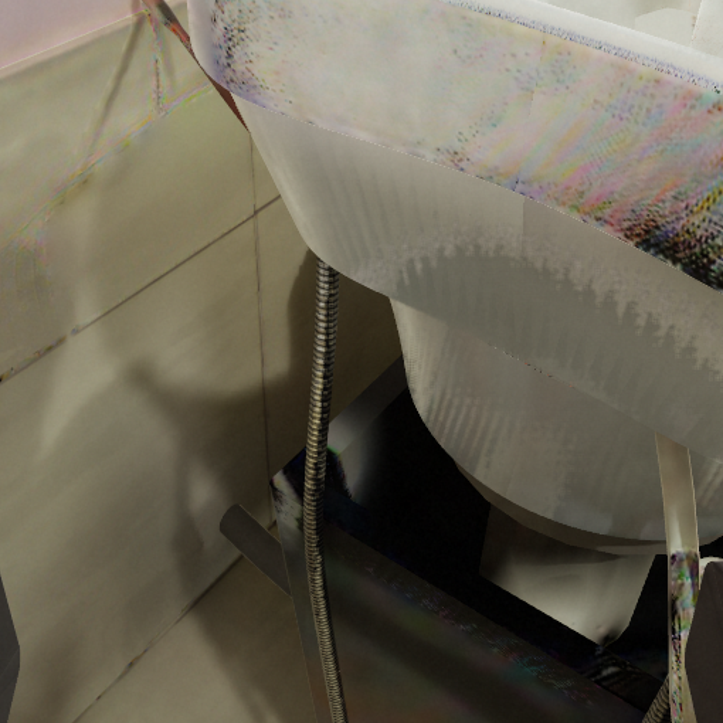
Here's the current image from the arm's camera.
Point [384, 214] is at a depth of 38.1 cm.
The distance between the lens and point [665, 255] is 29.0 cm.
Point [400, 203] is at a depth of 37.0 cm.
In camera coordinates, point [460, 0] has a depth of 29.2 cm.
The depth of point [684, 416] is 35.2 cm.
